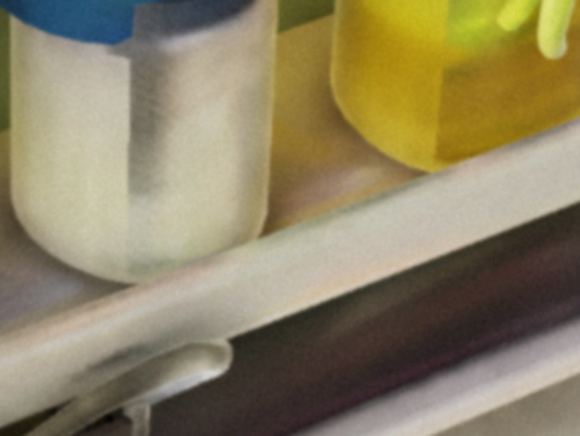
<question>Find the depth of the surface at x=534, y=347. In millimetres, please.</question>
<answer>1185mm.</answer>
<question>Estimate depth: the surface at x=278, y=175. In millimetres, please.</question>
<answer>1138mm.</answer>
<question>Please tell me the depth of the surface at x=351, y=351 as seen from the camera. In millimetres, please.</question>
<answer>1148mm.</answer>
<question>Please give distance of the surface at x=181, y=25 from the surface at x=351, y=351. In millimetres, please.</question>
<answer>139mm.</answer>
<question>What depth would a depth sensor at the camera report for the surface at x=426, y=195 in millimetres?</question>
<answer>1111mm.</answer>
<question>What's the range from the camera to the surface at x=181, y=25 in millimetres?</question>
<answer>1045mm.</answer>
